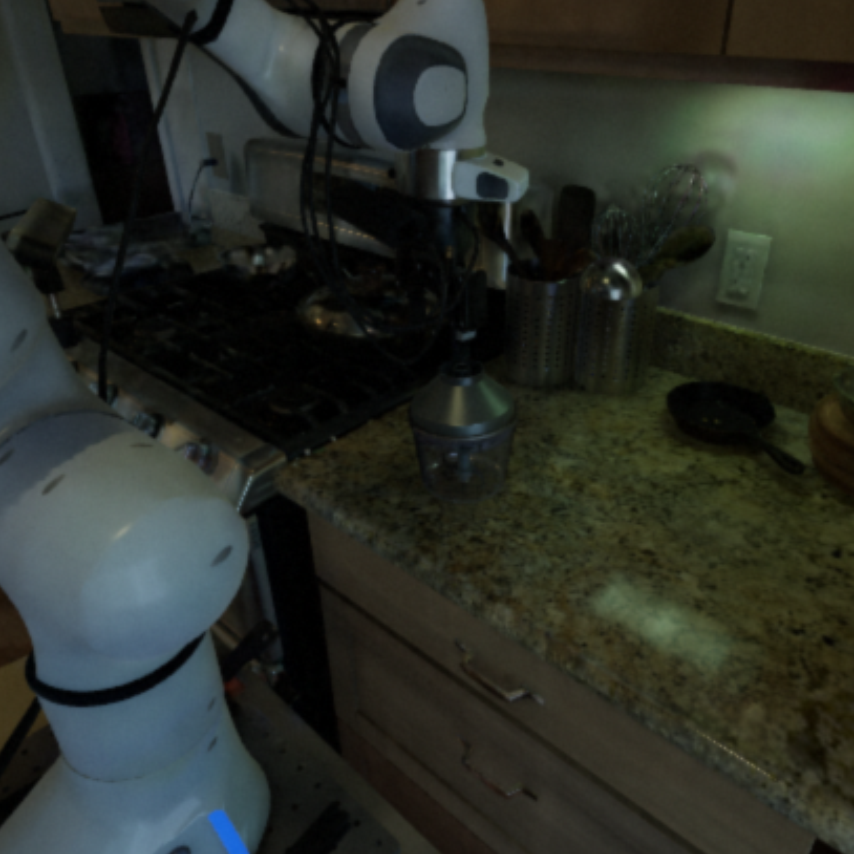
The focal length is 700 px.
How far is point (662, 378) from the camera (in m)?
1.194
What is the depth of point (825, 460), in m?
0.915
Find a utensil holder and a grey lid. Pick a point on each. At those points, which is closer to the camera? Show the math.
Utensil holder: at (525, 290), depth ≈ 108.5 cm
Grey lid: at (462, 408), depth ≈ 81.6 cm
Comparison: 81.6 < 108.5
Closer: grey lid
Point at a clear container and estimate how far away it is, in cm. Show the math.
Location: (445, 464)
Opposite edges: (420, 466), (507, 463)
Size in pixels = √((507 − 420)² + (466 − 463)²) = 87 px
Physical size ≈ 10.9 cm
Depth = focal length × physical size ÷ size in pixels = 700 × 10.9 ÷ 87 = 87.7 cm
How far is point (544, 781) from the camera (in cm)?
84.3
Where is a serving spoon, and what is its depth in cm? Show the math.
Location: (687, 246)
Opposite edges: (665, 267), (706, 225)
Size in pixels = √((706 − 665)² + (267 − 225)²) = 59 px
Physical size ≈ 8.0 cm
Depth = focal length × physical size ÷ size in pixels = 700 × 8.0 ÷ 59 = 94.9 cm
